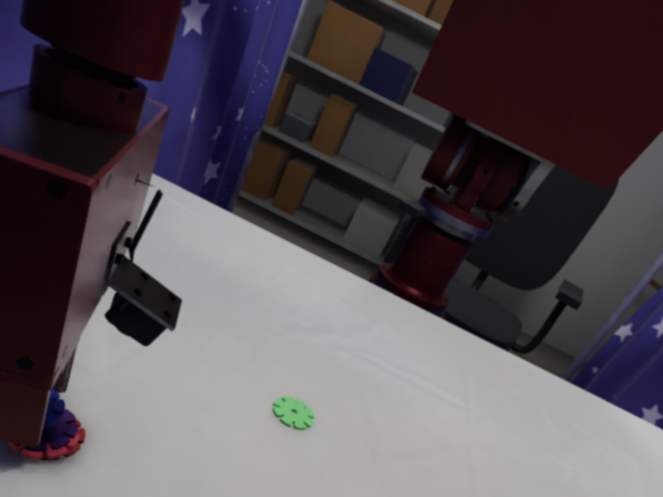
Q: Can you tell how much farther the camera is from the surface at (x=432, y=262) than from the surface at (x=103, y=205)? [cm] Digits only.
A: 62.3
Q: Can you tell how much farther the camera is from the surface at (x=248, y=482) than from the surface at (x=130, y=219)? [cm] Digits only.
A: 3.8
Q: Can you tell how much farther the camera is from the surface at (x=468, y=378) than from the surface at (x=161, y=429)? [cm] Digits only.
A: 25.0
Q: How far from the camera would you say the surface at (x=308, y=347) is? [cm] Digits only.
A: 44.0
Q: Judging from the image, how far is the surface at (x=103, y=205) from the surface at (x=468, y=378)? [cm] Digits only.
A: 46.6
